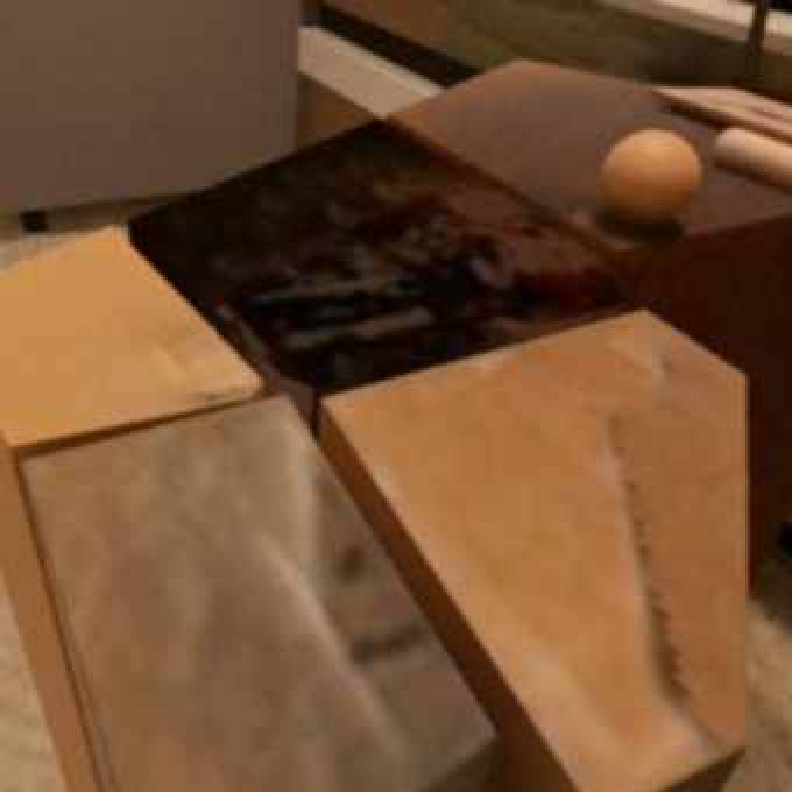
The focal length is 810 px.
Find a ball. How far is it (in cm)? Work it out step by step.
Location: (669, 185)
Edge pixels: (617, 144), (684, 211)
Apparent size = √((684 − 617)² + (211 − 144)²) = 95 px
Actual size ≈ 4.6 cm
Depth = focal length × actual size ÷ apparent size = 810 × 4.6 ÷ 95 = 39.2 cm
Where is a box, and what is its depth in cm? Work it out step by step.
Location: (357, 767)
Edge pixels: (83, 716), (430, 628)
Apparent size = √((430 − 83)² + (716 − 628)²) = 358 px
Actual size ≈ 8.0 cm
Depth = focal length × actual size ÷ apparent size = 810 × 8.0 ÷ 358 = 18.1 cm
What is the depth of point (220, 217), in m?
0.386
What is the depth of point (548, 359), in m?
0.301
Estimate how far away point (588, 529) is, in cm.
22.8
